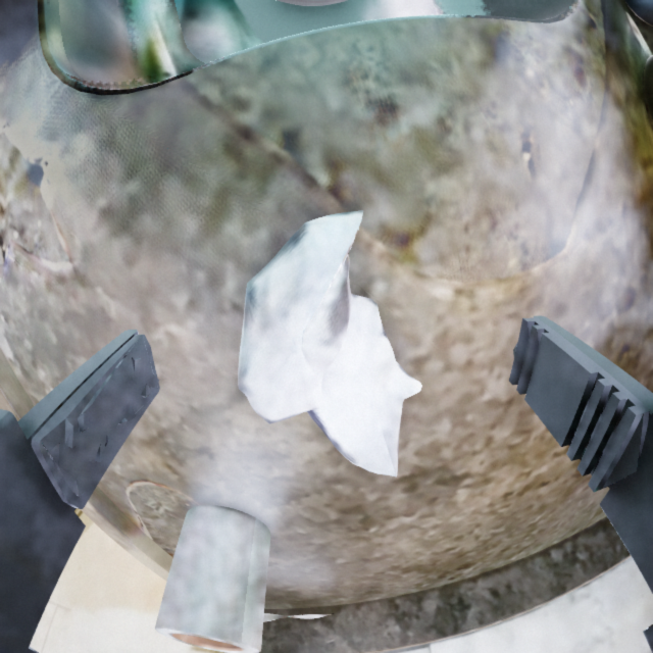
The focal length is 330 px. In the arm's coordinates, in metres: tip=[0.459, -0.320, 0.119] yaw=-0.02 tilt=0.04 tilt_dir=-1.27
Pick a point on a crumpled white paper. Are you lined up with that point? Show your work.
Crumpled white paper: at (296, 344)
Where the gripper would land: (331, 289)
Gap right in the picture ≈ -0.013 m
Gap up in the picture ≈ -0.017 m
Picture right, in the arm's axes = (cos(yaw), sin(yaw)) = (cos(-0.02), sin(-0.02)) = (1.000, -0.020)
Picture up, in the arm's axes = (-sin(yaw), cos(yaw)) = (0.020, 1.000)
Move = gap right * picture right + gap up * picture up = -0.013 * (1.000, -0.020) + (-0.017) * (0.020, 1.000) = (-0.013, -0.017) m
New position = tip + move = (0.459, -0.320) + (-0.013, -0.017) = (0.446, -0.337) m
Distance to move = sqrt((-0.013)^2 + (-0.017)^2) = 0.021 m
Lined up (within 0.02 m)? 0.021 >= 0.02, so no
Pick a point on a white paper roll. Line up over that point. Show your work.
White paper roll: at (197, 597)
Where the gripper would land: (331, 289)
Gap right in the picture ≈ -0.085 m
Gap up in the picture ≈ -0.168 m
Picture right, in the arm's axes = (cos(yaw), sin(yaw)) = (cos(-0.02), sin(-0.02)) = (1.000, -0.020)
Picture up, in the arm's axes = (-sin(yaw), cos(yaw)) = (0.020, 1.000)
Move = gap right * picture right + gap up * picture up = -0.085 * (1.000, -0.020) + (-0.168) * (0.020, 1.000) = (-0.088, -0.166) m
New position = tip + move = (0.459, -0.320) + (-0.088, -0.166) = (0.371, -0.486) m
Distance to move = sqrt((-0.088)^2 + (-0.166)^2) = 0.188 m
Lined up already (within 0.02 m)? 0.188 >= 0.02, so no
